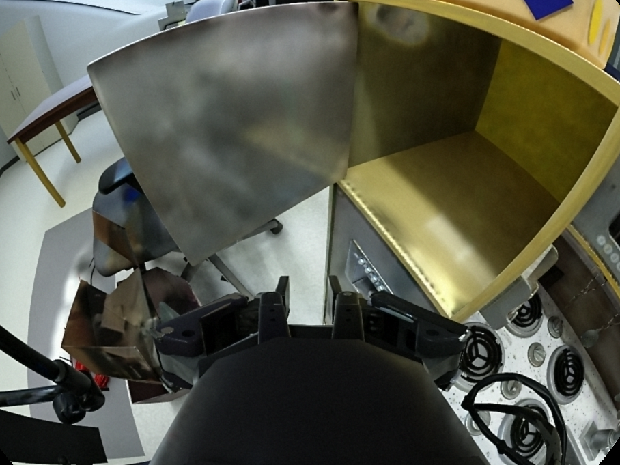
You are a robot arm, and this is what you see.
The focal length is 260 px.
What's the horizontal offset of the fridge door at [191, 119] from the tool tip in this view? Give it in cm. 9.2 left
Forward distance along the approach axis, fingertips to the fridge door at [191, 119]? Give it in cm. 1.1
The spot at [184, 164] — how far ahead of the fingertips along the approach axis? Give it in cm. 2.9
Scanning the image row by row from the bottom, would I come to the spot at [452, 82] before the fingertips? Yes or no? No
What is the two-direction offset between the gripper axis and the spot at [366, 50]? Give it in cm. 7.0 right; 24.3 up
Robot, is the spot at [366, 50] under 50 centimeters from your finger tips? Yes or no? Yes
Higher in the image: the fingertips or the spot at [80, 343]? The fingertips
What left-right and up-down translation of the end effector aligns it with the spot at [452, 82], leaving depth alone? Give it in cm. 24.7 right; 26.7 up
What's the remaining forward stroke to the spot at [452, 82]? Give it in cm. 19.6
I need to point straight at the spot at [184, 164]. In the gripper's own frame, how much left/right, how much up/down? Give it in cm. 10.5 left; 9.6 up
